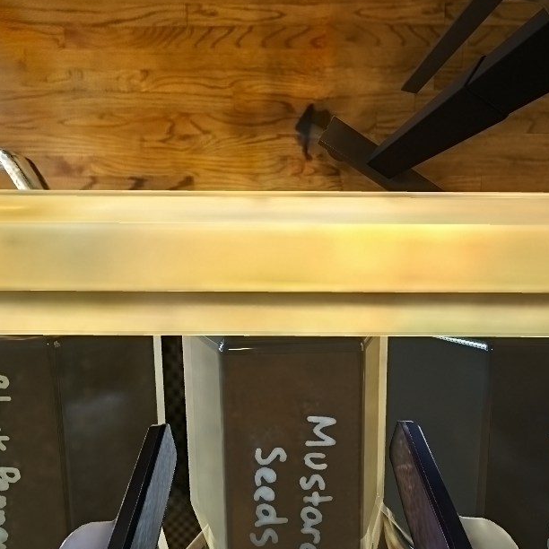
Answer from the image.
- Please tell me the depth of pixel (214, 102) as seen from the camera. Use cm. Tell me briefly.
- Around 88.8 cm.
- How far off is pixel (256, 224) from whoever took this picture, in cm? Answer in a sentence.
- It's about 5.0 cm away.
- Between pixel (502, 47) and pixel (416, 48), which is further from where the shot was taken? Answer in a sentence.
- Pixel (416, 48) lies farther out.
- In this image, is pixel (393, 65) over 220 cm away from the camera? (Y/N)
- N.
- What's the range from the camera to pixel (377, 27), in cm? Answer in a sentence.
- I'd say 87.8 cm.
